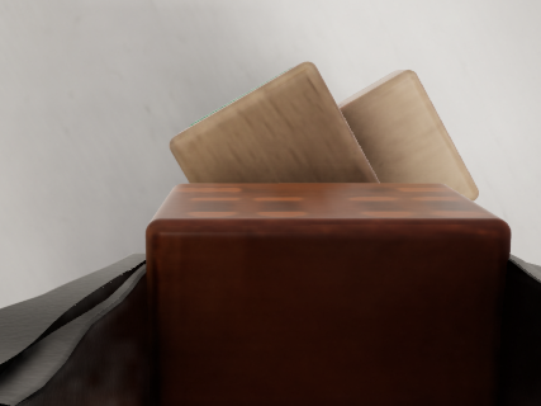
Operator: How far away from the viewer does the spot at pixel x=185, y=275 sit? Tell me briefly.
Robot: Around 9.1 centimeters.
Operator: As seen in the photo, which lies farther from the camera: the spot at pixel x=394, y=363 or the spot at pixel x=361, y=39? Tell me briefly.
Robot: Probably the spot at pixel x=361, y=39.
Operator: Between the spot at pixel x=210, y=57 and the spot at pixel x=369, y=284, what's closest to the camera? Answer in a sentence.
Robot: The spot at pixel x=369, y=284 is the nearer one.
